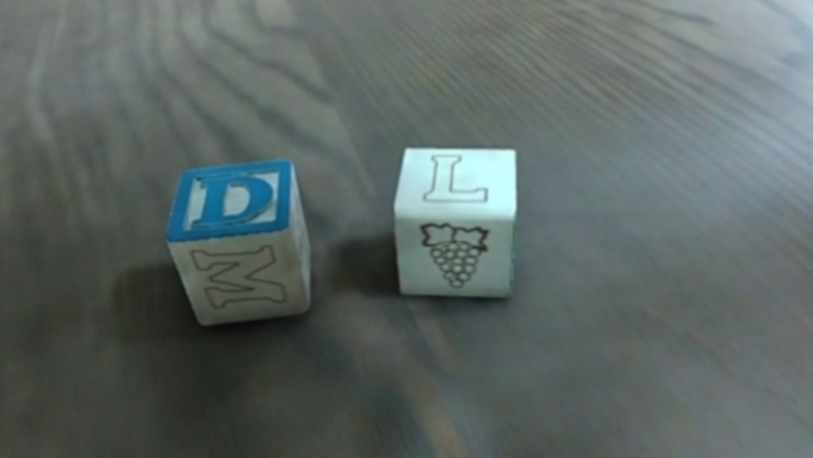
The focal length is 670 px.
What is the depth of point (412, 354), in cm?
17.1
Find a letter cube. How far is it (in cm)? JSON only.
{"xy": [255, 231], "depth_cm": 16.2}
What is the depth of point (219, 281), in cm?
17.1
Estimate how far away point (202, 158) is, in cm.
24.4
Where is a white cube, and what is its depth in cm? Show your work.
Pixel: (458, 231)
Edge pixels: (454, 149), (454, 295)
Size in the image = 295 - 149 = 146 px
Actual size ≈ 4.0 cm
Depth = focal length × actual size / size in the image = 670 × 4.0 / 146 = 18.4 cm
